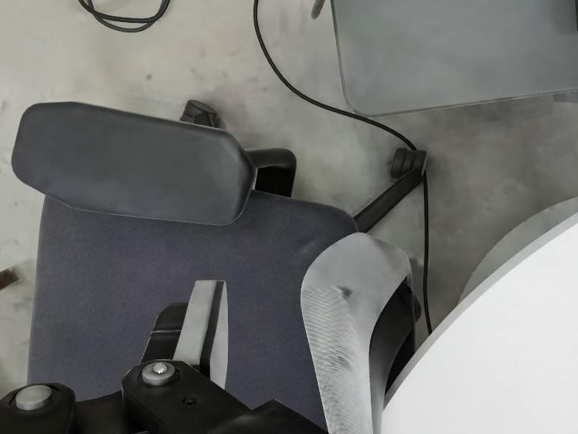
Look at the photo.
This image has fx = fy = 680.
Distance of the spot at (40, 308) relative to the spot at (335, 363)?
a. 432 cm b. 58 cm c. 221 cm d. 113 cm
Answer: b
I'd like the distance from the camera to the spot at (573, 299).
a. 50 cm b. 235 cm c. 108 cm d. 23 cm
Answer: a
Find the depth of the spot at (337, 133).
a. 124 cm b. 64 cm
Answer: a
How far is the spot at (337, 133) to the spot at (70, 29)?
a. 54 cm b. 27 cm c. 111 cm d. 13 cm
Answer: a
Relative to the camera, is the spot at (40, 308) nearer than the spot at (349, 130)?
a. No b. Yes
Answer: b
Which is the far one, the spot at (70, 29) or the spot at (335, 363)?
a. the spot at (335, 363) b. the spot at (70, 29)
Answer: b
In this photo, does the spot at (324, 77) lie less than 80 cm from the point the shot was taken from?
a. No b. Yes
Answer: a
